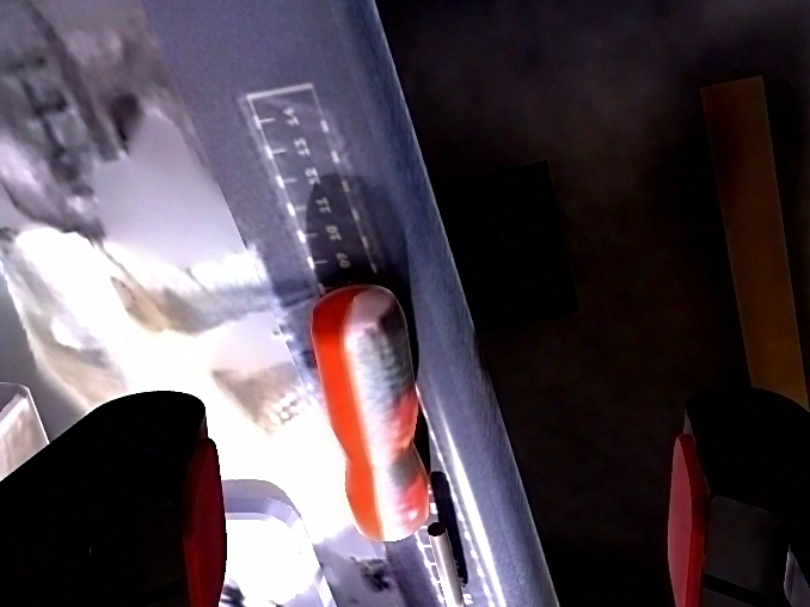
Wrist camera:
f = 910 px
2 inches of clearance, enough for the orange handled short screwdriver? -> yes
